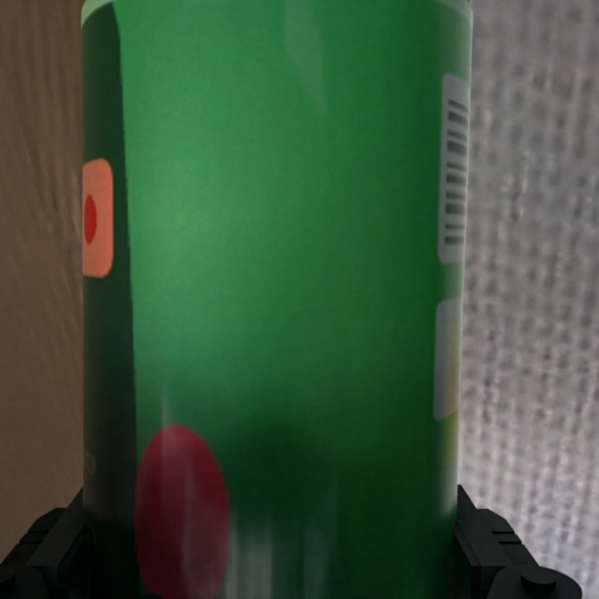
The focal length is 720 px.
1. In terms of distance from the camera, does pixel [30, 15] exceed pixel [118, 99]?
Yes.
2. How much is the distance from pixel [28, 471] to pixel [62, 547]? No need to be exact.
10 centimetres
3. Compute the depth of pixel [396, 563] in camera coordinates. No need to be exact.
Its depth is about 11 centimetres.
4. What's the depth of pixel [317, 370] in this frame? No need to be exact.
I'd estimate 10 centimetres.
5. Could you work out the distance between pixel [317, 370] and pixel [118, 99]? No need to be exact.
Close to 5 centimetres.
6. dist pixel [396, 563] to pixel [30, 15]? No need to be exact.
Close to 16 centimetres.
